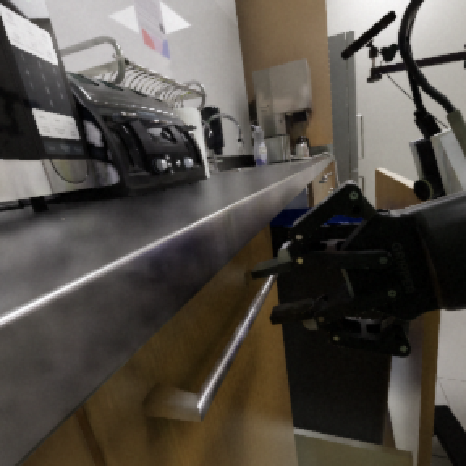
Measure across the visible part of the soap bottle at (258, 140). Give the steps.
Actual size ≈ 26.2 cm
Edges: (257, 126), (261, 166)
Apparent size = √((261 - 257)² + (166 - 126)²) = 40 px
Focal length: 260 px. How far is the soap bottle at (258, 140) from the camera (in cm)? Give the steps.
Distance = focal length · actual size / apparent size = 260 · 26.2 / 40 = 170.3 cm
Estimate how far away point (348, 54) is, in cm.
86.8
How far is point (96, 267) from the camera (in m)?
0.088
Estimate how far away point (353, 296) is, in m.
0.195
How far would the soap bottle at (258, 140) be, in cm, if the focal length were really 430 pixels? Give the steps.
Distance = focal length · actual size / apparent size = 430 · 26.2 / 40 = 281.6 cm
